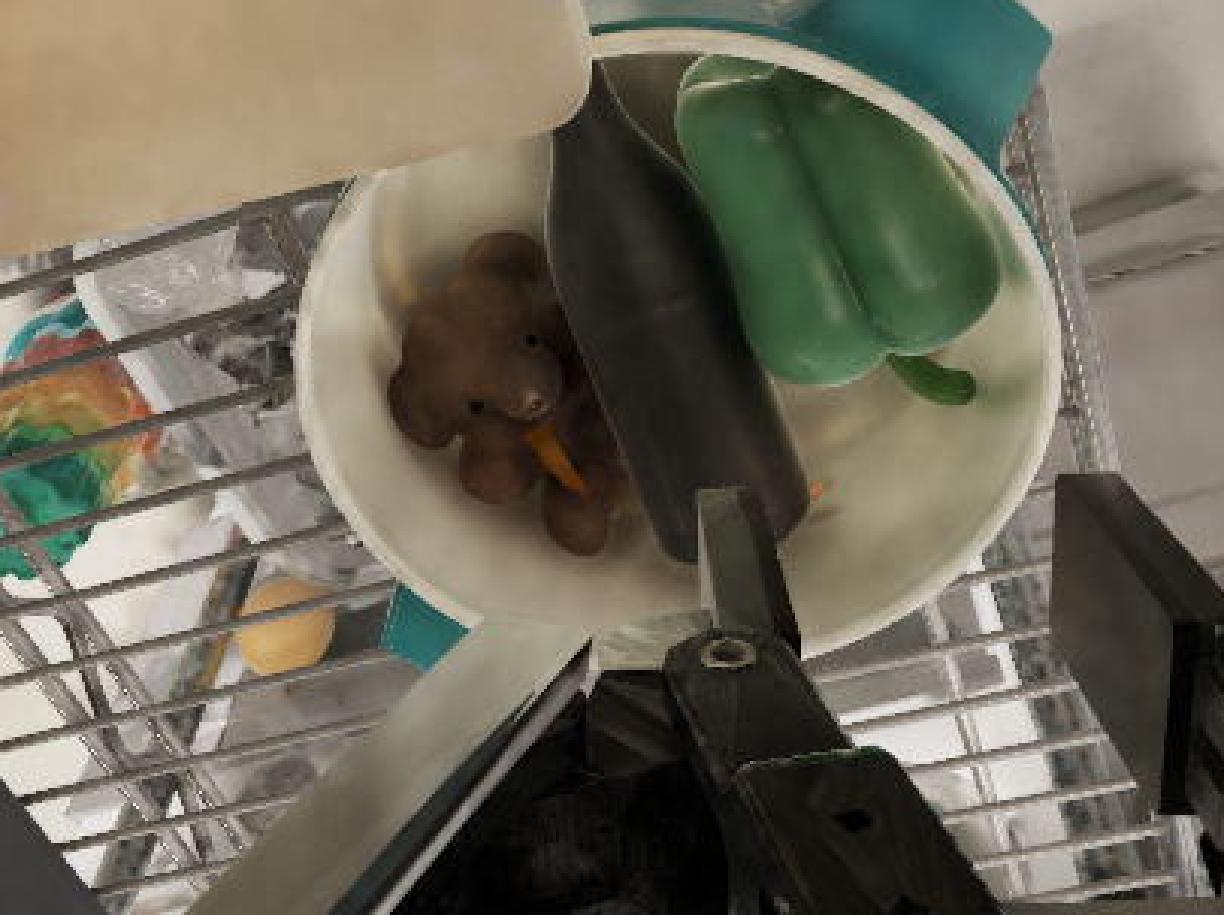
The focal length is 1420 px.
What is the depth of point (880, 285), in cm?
23.5
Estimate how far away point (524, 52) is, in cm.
14.9
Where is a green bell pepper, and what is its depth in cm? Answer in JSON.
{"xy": [884, 246], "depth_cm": 23.3}
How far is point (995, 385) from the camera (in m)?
0.253
